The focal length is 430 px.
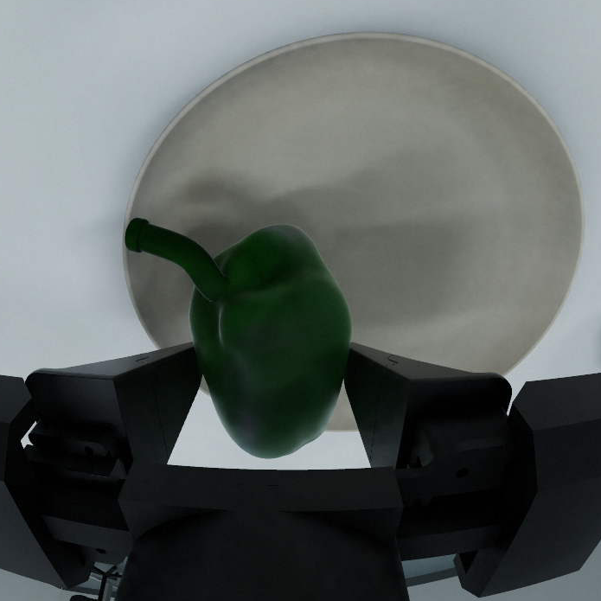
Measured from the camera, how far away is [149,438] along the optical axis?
115 millimetres

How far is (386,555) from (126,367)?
0.08m

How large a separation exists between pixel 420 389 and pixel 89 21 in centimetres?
18.7

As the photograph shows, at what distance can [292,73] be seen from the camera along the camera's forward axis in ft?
0.48

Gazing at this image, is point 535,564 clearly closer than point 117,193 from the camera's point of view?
Yes

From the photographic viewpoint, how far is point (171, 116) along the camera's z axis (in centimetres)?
16.9

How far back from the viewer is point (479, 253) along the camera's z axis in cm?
20.9

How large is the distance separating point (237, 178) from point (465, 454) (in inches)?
5.81

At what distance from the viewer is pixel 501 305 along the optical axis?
22.7 cm

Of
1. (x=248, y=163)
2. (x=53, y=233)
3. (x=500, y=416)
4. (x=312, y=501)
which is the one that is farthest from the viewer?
(x=53, y=233)

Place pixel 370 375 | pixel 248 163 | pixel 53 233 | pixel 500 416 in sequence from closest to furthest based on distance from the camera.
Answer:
pixel 500 416, pixel 370 375, pixel 248 163, pixel 53 233

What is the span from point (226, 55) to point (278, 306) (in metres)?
0.11

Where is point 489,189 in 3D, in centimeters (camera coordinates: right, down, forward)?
(9.1, -5.2, 18.6)

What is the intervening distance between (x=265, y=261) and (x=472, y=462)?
9.3cm

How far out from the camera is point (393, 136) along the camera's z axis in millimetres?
170

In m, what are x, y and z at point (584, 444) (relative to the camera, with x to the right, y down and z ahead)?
(0.061, 0.032, 0.074)

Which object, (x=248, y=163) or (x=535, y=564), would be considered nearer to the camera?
(x=535, y=564)

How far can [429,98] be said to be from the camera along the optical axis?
0.16 m

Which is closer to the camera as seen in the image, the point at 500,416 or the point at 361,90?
the point at 500,416

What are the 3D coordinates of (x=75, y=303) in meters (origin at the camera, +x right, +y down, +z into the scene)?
(-0.137, 0.003, 0.235)

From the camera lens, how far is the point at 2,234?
203mm

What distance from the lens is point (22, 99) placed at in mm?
157

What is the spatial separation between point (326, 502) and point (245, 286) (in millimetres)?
86
